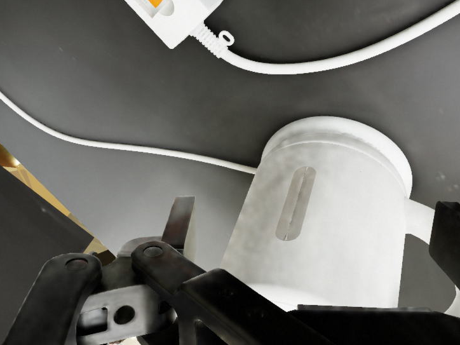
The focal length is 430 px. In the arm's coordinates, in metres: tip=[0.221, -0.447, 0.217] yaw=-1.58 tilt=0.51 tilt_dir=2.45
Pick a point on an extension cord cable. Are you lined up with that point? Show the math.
Extension cord cable: pixel (267, 68)
Where the gripper would land: (366, 19)
Offset right in the picture ≈ -0.067 m
Offset up in the picture ≈ -0.045 m
Picture right, in the arm's axes = (cos(yaw), sin(yaw)) = (cos(-1.58), sin(-1.58)) = (-0.009, -1.000)
Picture up, in the arm's axes = (-sin(yaw), cos(yaw)) = (1.000, -0.009)
Move = offset right × picture right + offset up × picture up = -0.067 × (-0.009, -1.000) + (-0.045) × (1.000, -0.009) = (-0.044, 0.067) m
Target = tip + move = (0.221, -0.447) + (-0.044, 0.067) = (0.177, -0.380) m
Length of the move = √((-0.044)² + 0.067²) = 0.080 m
Lined up (within 0.02 m)? 0.080 ≥ 0.02, so no
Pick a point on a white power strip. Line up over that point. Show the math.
White power strip: pixel (180, 16)
Where the gripper would land: (366, 19)
Offset right in the picture ≈ -0.127 m
Offset up in the picture ≈ 0.001 m
Picture right, in the arm's axes = (cos(yaw), sin(yaw)) = (cos(-1.58), sin(-1.58)) = (-0.009, -1.000)
Picture up, in the arm's axes = (-sin(yaw), cos(yaw)) = (1.000, -0.009)
Move = offset right × picture right + offset up × picture up = -0.127 × (-0.009, -1.000) + 0.001 × (1.000, -0.009) = (0.002, 0.127) m
Target = tip + move = (0.221, -0.447) + (0.002, 0.127) = (0.223, -0.320) m
Length of the move = √(0.002² + 0.127²) = 0.127 m
Lined up before the move (within 0.02 m)? 0.127 ≥ 0.02, so no
